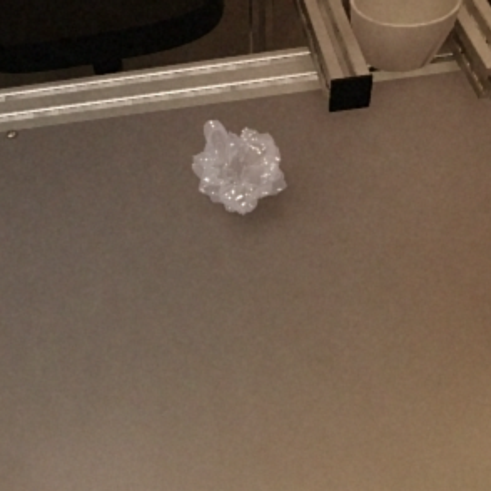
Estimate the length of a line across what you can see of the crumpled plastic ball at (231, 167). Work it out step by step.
True size ≈ 6.7 cm
Edges: (192, 155), (285, 184)
Apparent size = √((285 - 192)² + (184 - 155)²) = 97 px
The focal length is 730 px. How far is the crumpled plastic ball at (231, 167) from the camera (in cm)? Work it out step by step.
Depth = focal length × true size / apparent size = 730 × 6.7 / 97 = 50.4 cm
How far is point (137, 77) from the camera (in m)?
0.637
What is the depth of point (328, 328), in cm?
43.8
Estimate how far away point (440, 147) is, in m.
0.523
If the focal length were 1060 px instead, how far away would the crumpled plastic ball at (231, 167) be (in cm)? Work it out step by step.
Depth = focal length × true size / apparent size = 1060 × 6.7 / 97 = 73.2 cm
